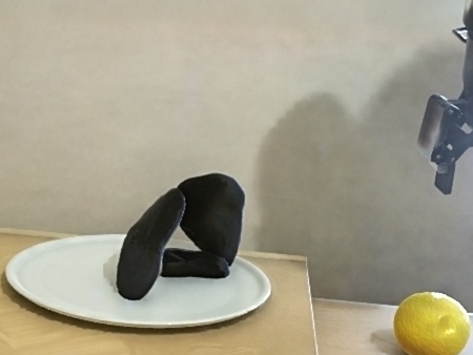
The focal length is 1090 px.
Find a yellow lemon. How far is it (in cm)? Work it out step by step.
Position in the image: (427, 322)
Endpoints: (396, 309), (465, 344)
Apparent span = √((465 − 396)² + (344 − 309)²) = 77 px
Real span ≈ 7.1 cm
Depth = focal length × real span / apparent span = 1090 × 7.1 / 77 = 100.5 cm
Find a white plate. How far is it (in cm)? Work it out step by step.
Position in the image: (83, 288)
Endpoints: (7, 263), (264, 300)
Apparent span = √((264 − 7)² + (300 − 263)²) = 260 px
Real span ≈ 26.3 cm
Depth = focal length × real span / apparent span = 1090 × 26.3 / 260 = 110.3 cm
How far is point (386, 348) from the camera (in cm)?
109.7
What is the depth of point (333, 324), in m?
1.153
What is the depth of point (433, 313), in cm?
104.0
